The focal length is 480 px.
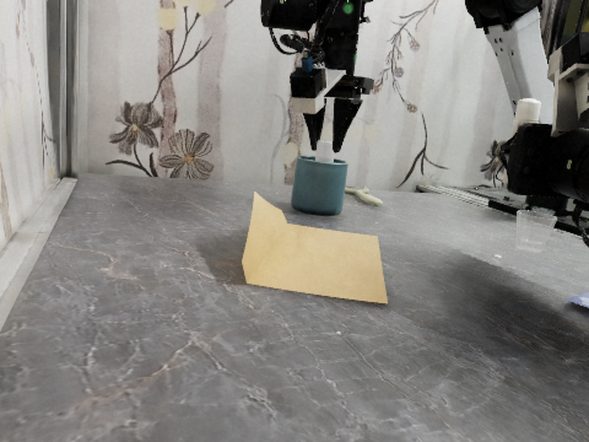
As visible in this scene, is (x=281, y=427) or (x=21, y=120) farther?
(x=21, y=120)

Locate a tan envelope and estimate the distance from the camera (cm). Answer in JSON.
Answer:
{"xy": [336, 252], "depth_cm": 49.3}

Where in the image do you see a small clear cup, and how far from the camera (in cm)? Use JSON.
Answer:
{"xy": [529, 238], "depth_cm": 59.7}

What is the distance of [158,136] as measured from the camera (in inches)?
35.37

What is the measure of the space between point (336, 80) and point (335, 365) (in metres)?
0.420

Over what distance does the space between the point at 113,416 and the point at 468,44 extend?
42.88 inches

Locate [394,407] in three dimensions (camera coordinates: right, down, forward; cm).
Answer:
(5.0, 9.2, 24.2)

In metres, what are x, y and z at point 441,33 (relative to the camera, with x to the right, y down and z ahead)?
(0.315, -0.402, 1.046)

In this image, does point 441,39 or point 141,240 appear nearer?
point 141,240

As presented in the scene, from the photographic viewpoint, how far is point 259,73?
3.053 feet

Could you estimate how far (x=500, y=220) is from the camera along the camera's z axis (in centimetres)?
79.9

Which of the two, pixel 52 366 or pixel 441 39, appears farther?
pixel 441 39

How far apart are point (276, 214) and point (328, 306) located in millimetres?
215

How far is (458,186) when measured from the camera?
1.157 m

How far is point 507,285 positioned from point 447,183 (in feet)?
2.358

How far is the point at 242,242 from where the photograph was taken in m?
0.497

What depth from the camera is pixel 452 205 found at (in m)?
0.893

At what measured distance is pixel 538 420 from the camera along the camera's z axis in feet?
0.806

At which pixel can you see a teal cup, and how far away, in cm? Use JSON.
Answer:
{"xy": [328, 187], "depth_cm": 65.5}

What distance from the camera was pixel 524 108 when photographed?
0.528 m
